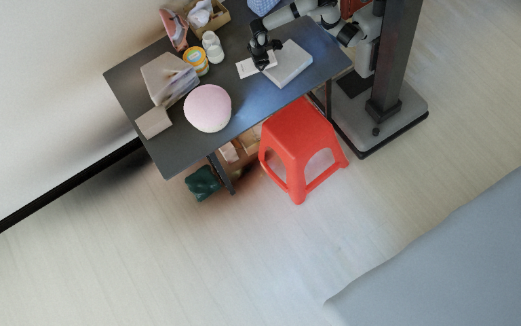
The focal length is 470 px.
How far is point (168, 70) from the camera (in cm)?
209.2
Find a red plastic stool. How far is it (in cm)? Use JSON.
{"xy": [287, 127], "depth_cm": 234.6}
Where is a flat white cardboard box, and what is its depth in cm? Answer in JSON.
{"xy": [246, 70], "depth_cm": 209.6}
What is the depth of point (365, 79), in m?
2.69
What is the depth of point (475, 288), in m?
1.89
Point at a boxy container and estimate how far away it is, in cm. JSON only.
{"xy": [163, 83], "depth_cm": 206.8}
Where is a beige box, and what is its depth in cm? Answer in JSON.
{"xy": [161, 123], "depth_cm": 208.3}
